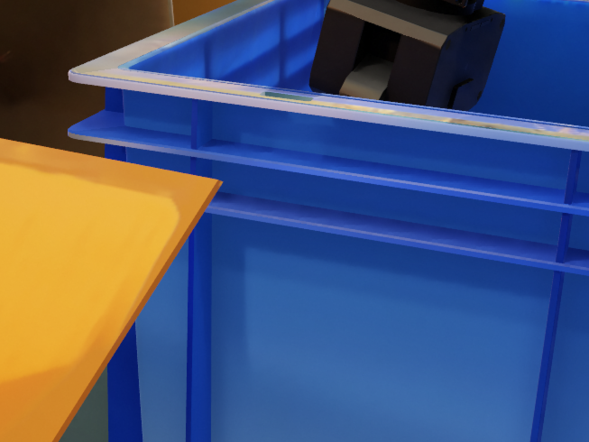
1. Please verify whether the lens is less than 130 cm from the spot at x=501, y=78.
Yes
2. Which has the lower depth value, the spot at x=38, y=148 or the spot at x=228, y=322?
The spot at x=38, y=148
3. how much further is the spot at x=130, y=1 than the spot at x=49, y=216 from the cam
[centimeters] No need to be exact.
Roughly 48 cm
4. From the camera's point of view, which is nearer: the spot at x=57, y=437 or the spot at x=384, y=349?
The spot at x=57, y=437
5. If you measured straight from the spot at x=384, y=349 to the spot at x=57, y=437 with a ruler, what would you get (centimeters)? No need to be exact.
Roughly 18 cm
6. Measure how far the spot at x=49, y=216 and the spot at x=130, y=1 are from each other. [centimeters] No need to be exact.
Roughly 51 cm
